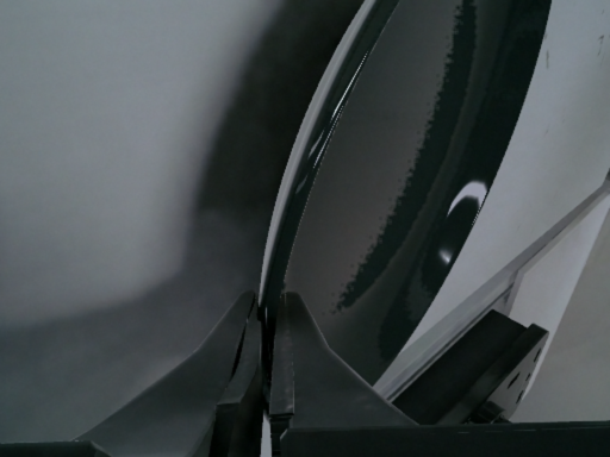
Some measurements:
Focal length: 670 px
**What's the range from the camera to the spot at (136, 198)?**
It's about 0.130 m away.

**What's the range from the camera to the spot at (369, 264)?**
It's about 0.212 m away.

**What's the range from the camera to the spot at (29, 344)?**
It's about 0.125 m away.

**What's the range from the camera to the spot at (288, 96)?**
It's about 0.153 m away.

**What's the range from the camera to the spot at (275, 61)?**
It's about 0.144 m away.

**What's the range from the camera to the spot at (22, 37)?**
It's about 0.098 m away.

